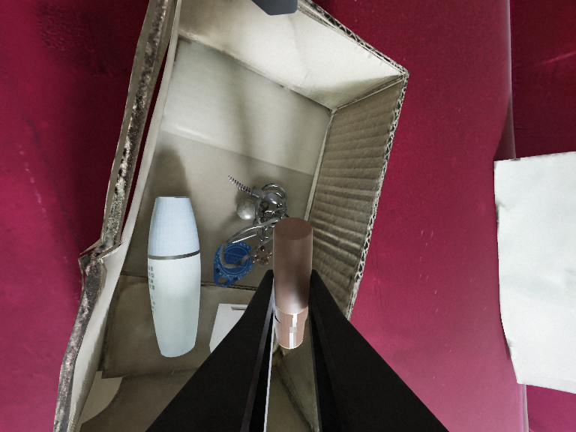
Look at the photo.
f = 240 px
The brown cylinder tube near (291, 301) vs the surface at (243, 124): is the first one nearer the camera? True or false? true
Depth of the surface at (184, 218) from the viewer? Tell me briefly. The surface at (184, 218) appears at a camera distance of 0.131 metres.
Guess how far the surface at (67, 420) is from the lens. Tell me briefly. Measured from the camera, the surface at (67, 420) is 0.081 metres away.
